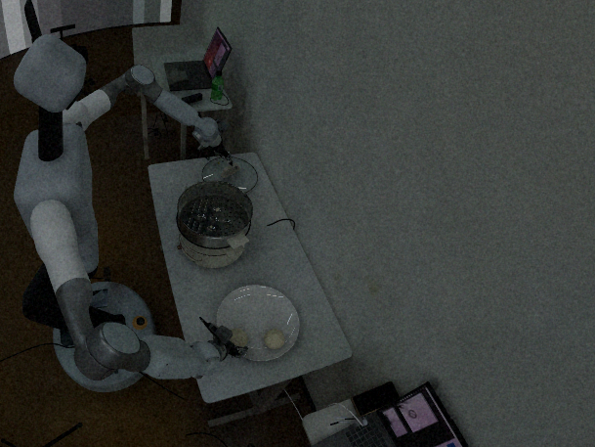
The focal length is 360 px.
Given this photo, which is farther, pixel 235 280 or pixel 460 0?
pixel 235 280

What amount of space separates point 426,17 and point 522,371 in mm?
858

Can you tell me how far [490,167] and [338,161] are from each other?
24.44 inches

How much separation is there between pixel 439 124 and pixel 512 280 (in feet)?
1.301

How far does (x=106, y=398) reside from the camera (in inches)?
62.67

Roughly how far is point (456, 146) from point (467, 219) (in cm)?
17.0

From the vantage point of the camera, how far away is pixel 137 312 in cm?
178.3

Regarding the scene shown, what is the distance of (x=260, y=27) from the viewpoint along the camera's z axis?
1659 millimetres

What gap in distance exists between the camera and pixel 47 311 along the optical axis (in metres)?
1.282

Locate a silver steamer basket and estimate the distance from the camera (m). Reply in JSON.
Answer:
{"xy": [226, 191], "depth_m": 1.492}

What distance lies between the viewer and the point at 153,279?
2127 mm

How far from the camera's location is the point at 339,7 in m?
1.051

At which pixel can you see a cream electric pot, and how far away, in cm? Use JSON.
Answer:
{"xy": [204, 259], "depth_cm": 138.7}

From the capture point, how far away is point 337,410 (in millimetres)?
1030

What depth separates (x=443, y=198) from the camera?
83.4 centimetres

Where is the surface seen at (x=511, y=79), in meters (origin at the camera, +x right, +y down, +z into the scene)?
(0.425, -0.288, 0.595)

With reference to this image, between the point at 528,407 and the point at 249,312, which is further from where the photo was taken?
the point at 249,312

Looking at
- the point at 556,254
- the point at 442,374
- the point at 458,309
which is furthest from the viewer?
the point at 442,374

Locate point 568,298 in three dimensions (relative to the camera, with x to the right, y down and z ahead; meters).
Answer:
(0.521, 0.140, 0.550)
